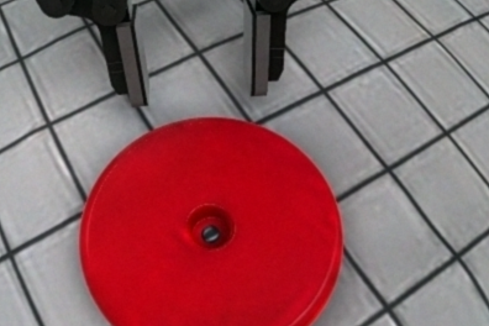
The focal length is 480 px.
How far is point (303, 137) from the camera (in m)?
0.201
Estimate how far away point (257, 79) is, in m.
0.181
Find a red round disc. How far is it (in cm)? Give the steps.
Position in the image: (254, 273)
Opposite edges: (79, 243), (343, 243)
Size in pixels = 343 - 79 = 264 px
Real size ≈ 9.5 cm
Depth = focal length · real size / size in pixels = 480 · 9.5 / 264 = 17.3 cm
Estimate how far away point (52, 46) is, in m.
0.221
